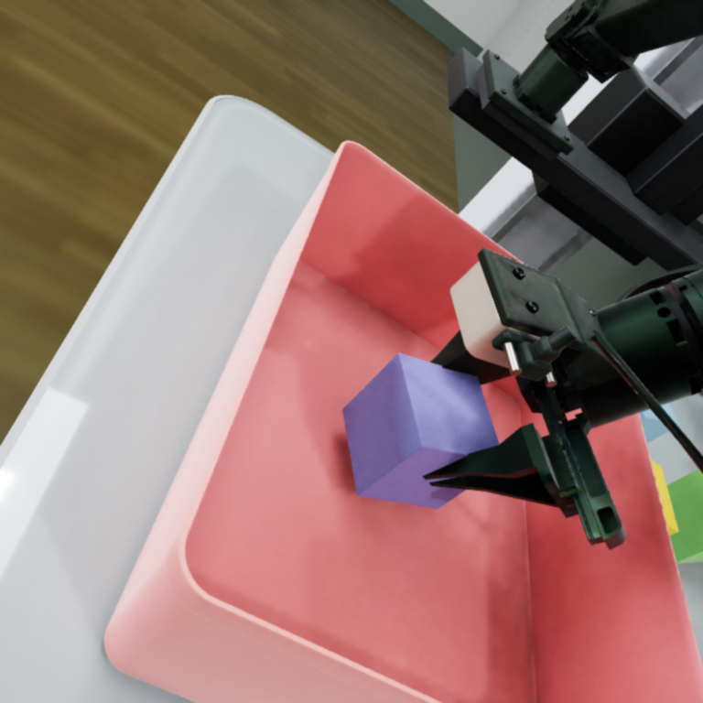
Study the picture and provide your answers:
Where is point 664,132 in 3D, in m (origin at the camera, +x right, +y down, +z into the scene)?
(0.429, -0.301, 0.878)

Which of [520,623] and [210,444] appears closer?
[210,444]

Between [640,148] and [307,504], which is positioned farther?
[640,148]

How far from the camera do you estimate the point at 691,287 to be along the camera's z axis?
306mm

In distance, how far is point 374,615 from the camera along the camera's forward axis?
0.335m

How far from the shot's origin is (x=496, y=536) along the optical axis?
42.6 centimetres

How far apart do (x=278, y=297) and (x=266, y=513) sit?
0.120m

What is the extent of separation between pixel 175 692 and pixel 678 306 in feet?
0.921

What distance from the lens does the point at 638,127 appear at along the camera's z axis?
87.7cm

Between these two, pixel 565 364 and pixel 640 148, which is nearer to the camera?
pixel 565 364

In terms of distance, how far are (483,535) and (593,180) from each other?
56.8 centimetres

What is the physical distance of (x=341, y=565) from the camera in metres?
0.342

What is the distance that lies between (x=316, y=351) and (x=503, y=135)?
482 millimetres

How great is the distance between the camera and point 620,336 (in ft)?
1.016

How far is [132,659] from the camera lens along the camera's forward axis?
0.241 meters

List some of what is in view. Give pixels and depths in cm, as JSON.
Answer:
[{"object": "purple block", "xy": [405, 416], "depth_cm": 33.5}]

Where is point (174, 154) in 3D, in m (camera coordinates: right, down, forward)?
(-0.484, -0.539, 1.749)

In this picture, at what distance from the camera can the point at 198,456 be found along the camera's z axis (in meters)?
0.269
